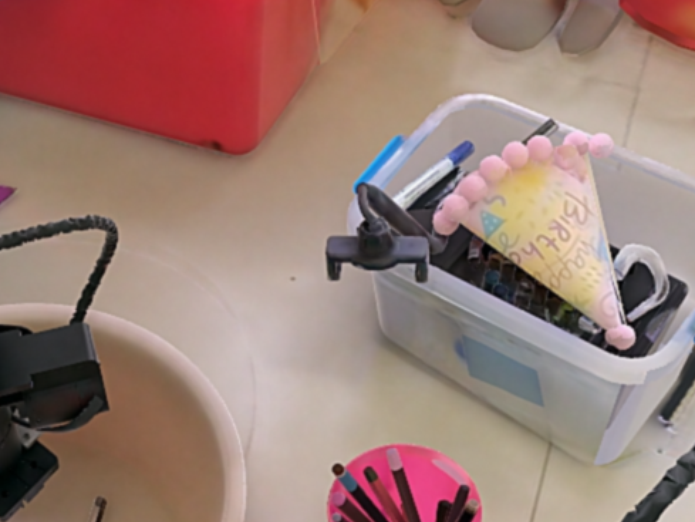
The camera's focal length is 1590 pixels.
Prompt: What's the z-distance of the black phone holder at (392, 245) from the camera in m? A rough figure will do. Tell me briefly.
Response: Roughly 1.2 meters.

Prompt: Tell me if the white marker at (402, 199) is beyond 0.6 meters from the camera.
Response: yes

Prompt: What's the depth of the spot at (211, 33) in this frame in m? A rough figure will do. Tell me briefly.
Response: About 1.4 meters.

Prompt: Give me the range from the camera to the yellow party hat at (566, 249). Use m. A rough figure will do. Tell me briefly.
Response: About 1.3 meters.

Prompt: Depth to the spot at (437, 462), please. Use m. A rough figure will do. Tell me briefly.
Response: Depth: 1.2 meters.

Prompt: Report the point-to-point distance between the spot at (594, 248) and the white marker at (402, 199). Use m. A rough figure will do. Tell me briefly.
Response: approx 0.2 meters

Prompt: What's the z-distance of the dark pen at (367, 508) from the camera in m? A rough figure will do. Tell me briefly.
Response: 1.2 meters, roughly.

Prompt: Checking: how far is the spot at (555, 332) from my camera right now in m? A rough figure will do. Tell me briefly.
Response: Approximately 1.3 meters.

